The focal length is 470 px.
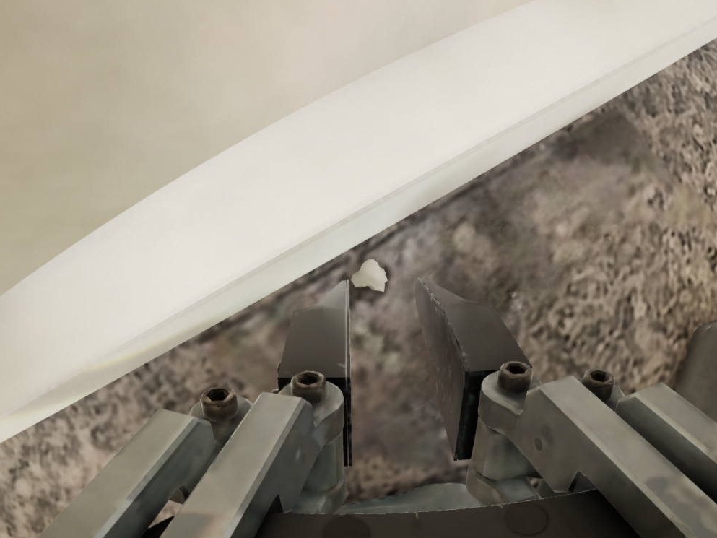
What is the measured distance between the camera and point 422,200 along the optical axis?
149 millimetres

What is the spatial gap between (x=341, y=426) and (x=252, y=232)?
66mm

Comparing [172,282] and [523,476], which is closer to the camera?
[523,476]

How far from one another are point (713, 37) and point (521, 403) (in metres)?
0.223

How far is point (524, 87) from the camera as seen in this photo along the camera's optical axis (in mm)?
125

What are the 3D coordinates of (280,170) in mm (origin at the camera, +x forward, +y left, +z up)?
(122, 21, 26)

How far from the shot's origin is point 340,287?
0.123 m

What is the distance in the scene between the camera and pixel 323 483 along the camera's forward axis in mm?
70

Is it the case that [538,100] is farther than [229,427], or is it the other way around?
[538,100]

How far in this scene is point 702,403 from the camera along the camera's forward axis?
0.431 ft

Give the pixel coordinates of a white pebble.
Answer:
[367, 272]

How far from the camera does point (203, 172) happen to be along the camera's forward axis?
0.123 metres

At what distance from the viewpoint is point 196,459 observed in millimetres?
52

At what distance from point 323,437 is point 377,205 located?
7.3cm

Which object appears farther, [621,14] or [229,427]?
[621,14]

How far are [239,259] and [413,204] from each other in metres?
0.058

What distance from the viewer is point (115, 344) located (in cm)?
11.7

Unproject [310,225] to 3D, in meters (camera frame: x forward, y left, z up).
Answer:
(0.120, 0.012, 0.011)
